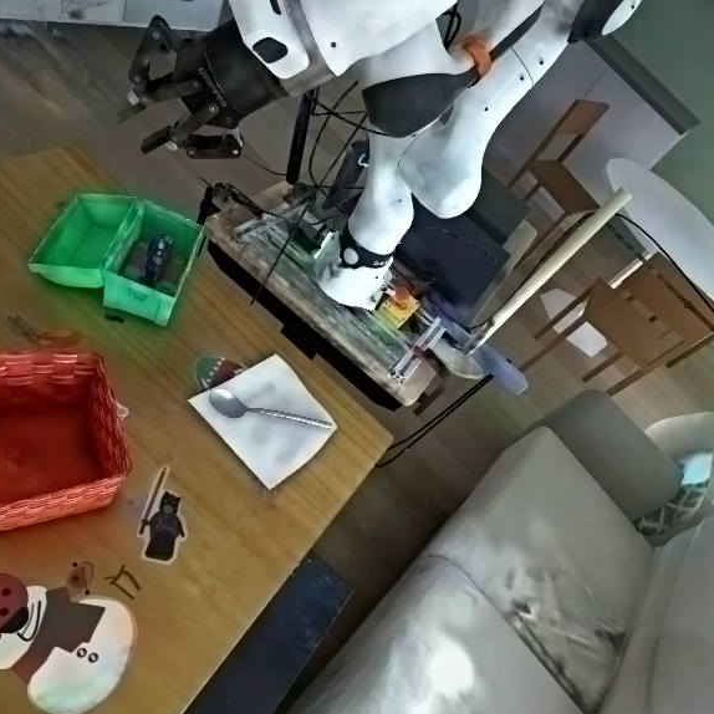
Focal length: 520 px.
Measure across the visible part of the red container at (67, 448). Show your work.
Actual size ≈ 14.9 cm
Edges: (12, 352), (54, 518)
Size in pixels = sqrt((54 - 12)^2 + (518 - 352)^2) = 171 px
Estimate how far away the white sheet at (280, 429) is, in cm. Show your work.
Actual size ≈ 13.8 cm
Edges: (233, 378), (308, 460)
Size in pixels = sqrt((308 - 233)^2 + (460 - 378)^2) = 111 px
Depth = focal length * actual size / size in pixels = 520 * 13.8 / 111 = 64.6 cm
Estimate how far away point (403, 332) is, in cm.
121.6
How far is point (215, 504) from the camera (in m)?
0.558
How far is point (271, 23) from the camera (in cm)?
42.5
